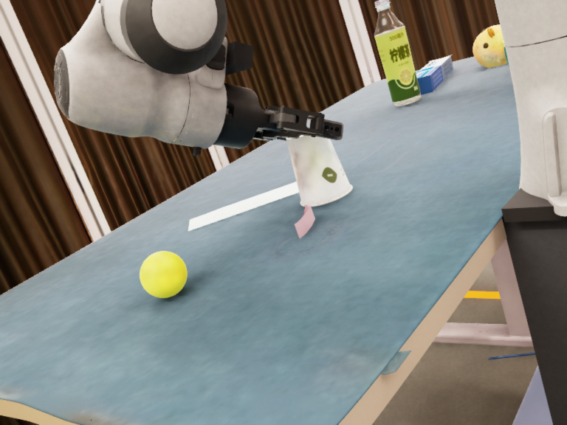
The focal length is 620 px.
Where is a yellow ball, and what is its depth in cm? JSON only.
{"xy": [159, 280], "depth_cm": 64.1}
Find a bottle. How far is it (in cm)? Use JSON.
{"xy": [388, 38], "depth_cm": 120.9}
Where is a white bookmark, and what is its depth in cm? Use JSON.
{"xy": [289, 189], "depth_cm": 93.2}
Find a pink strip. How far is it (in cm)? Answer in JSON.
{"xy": [308, 220], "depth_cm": 73.0}
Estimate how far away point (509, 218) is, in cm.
56.2
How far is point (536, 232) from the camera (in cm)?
56.8
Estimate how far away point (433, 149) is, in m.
0.877
